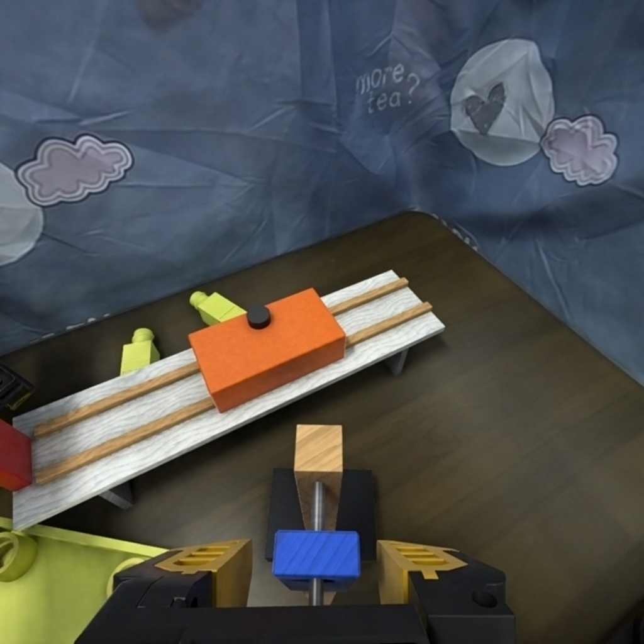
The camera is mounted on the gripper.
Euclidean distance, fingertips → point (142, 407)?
About 24.4 centimeters straight-line.
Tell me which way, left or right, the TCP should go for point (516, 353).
From what I can see, right.
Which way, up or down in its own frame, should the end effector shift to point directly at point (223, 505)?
Move the gripper down.
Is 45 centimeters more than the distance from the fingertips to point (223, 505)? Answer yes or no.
Yes.
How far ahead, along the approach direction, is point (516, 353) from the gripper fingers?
Looks like 28.7 centimeters.
